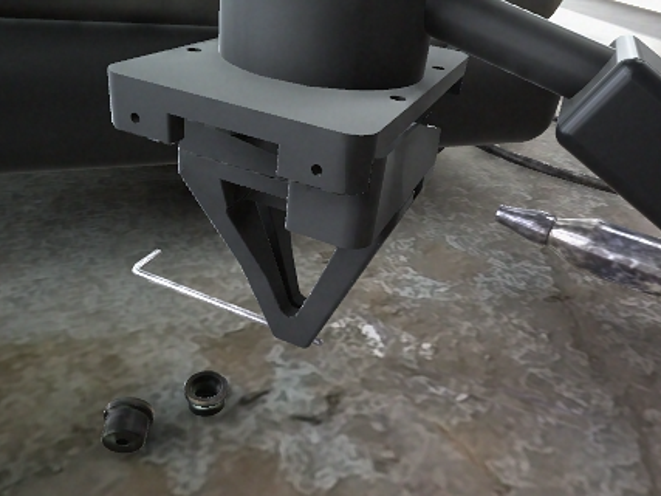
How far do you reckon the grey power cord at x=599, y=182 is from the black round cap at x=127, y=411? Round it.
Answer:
about 0.40 meters
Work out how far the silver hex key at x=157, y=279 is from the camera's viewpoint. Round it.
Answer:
about 0.22 meters
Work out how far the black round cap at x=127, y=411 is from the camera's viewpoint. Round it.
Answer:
about 0.19 meters
